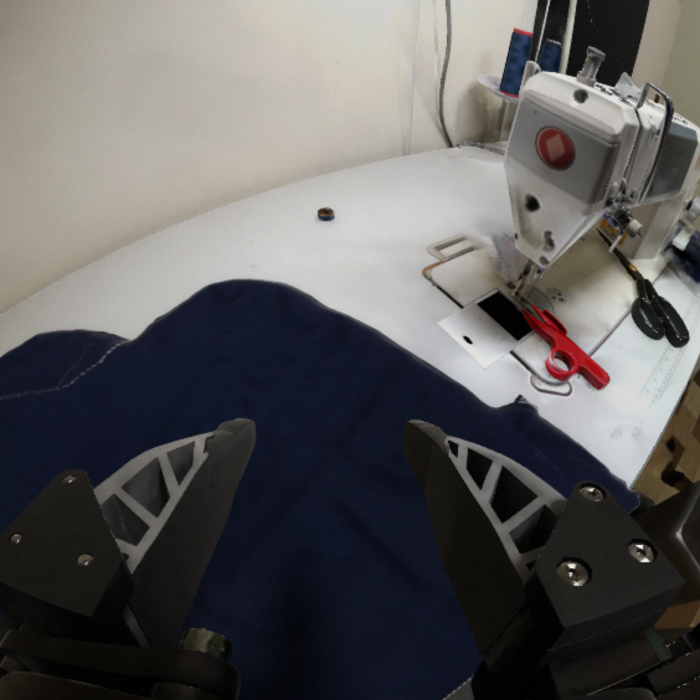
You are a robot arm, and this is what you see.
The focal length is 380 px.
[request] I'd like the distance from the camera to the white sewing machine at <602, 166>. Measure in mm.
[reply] Roughly 202 mm from the viewpoint.
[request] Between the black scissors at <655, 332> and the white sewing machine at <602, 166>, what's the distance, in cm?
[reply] Close to 24.9 cm.
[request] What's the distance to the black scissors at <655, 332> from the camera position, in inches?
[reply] It's about 13.5 in away.
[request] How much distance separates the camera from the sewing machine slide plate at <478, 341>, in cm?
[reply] 33.3 cm from the camera.
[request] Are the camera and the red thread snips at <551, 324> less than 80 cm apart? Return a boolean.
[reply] True
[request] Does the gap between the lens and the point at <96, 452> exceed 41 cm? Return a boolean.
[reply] False
